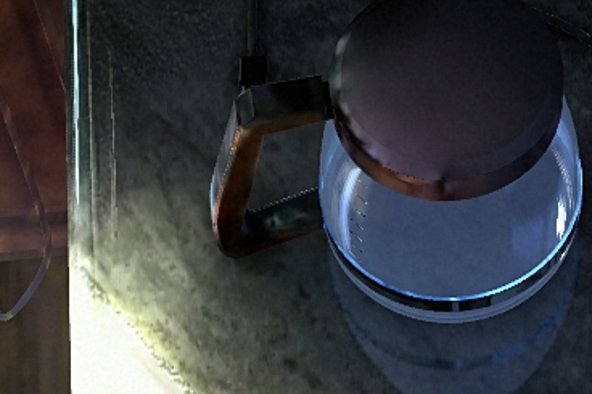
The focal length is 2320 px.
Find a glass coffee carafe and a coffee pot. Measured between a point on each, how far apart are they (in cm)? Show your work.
Glass coffee carafe: at (497, 261), depth ≈ 133.0 cm
Coffee pot: at (417, 82), depth ≈ 127.1 cm
Offset across the image ≈ 10.7 cm
Depth offset = 133.0 - 127.1 = 5.9 cm
Distance = √(offset across the image² + depth offset²) = √(10.7² + 5.9²) = 12.2 cm
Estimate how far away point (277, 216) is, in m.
1.404
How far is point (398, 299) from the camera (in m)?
1.373
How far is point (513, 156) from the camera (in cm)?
125.7
